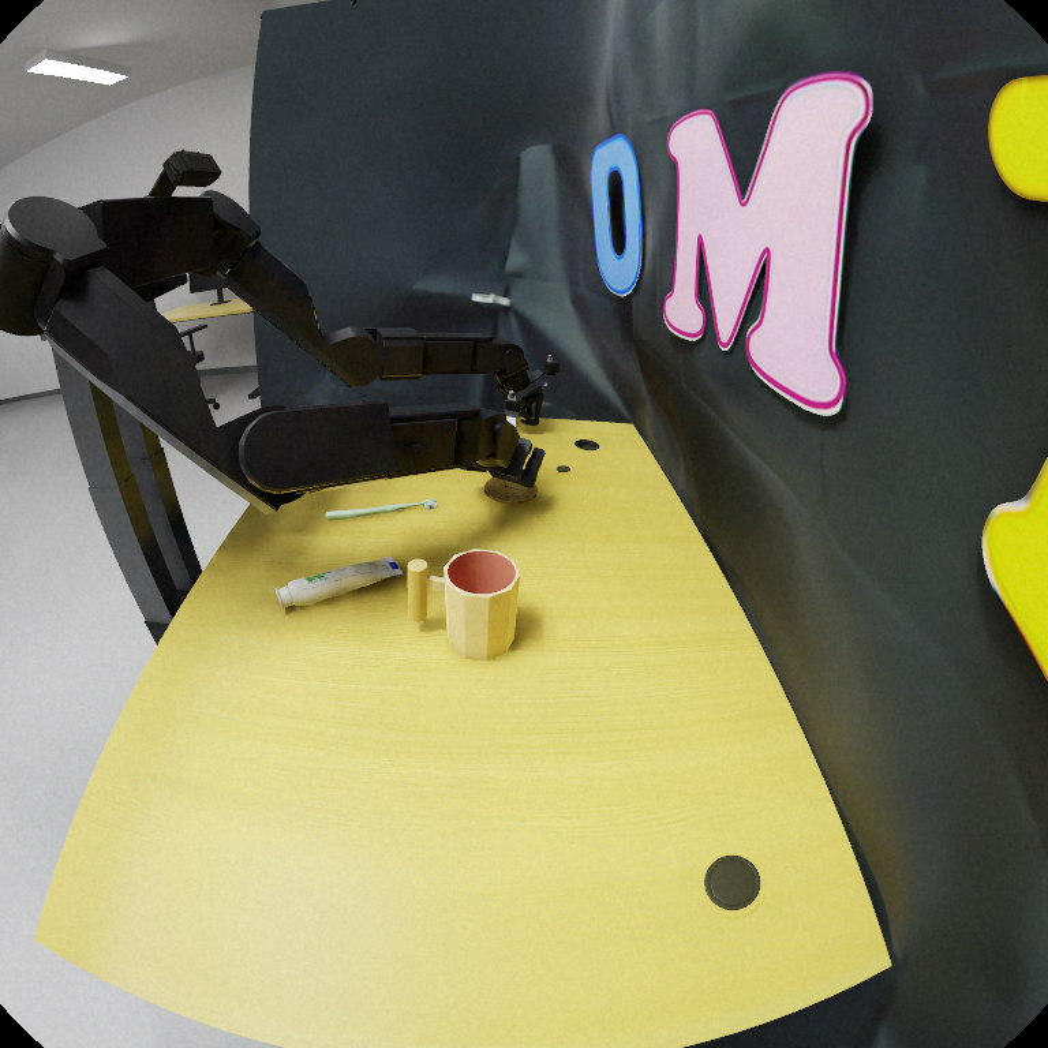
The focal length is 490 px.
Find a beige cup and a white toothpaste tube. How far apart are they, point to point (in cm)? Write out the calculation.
Beige cup: pixel (479, 618), depth ≈ 51.2 cm
White toothpaste tube: pixel (309, 590), depth ≈ 58.6 cm
Difference across the image ≈ 23.0 cm
Depth difference = 58.6 - 51.2 = 7.4 cm
Straight-line distance = √(difference across the image² + depth difference²) = √(23.0² + 7.4²) = 24.2 cm
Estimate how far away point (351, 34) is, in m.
0.840
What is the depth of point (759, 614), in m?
0.595
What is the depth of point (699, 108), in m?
0.395
